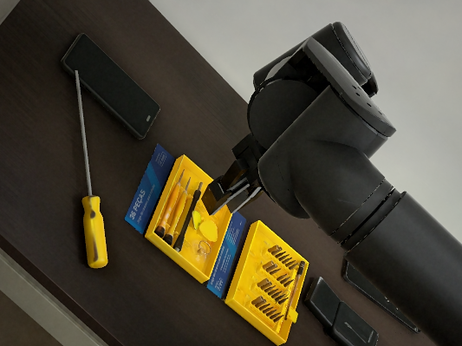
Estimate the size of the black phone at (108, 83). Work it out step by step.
Actual size: about 15.0 cm
Endpoints: (70, 47), (151, 125)
Size in the image = sqrt((151 - 70)^2 + (125 - 47)^2) = 112 px
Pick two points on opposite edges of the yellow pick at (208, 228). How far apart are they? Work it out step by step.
Actual size: about 3.0 cm
Endpoints: (202, 222), (217, 237)
Size in the image = sqrt((217 - 202)^2 + (237 - 222)^2) = 21 px
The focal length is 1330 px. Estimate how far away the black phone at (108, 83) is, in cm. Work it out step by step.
Depth = focal length * actual size / size in the image = 1330 * 15.0 / 112 = 178.1 cm
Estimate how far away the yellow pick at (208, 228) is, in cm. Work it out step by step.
Depth = focal length * actual size / size in the image = 1330 * 3.0 / 21 = 190.0 cm
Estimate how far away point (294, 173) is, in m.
1.238
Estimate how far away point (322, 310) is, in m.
1.845
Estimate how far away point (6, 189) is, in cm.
156.7
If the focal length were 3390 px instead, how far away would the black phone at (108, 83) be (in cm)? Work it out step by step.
Depth = focal length * actual size / size in the image = 3390 * 15.0 / 112 = 454.0 cm
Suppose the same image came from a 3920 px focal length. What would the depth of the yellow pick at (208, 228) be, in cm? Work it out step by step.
Depth = focal length * actual size / size in the image = 3920 * 3.0 / 21 = 560.0 cm
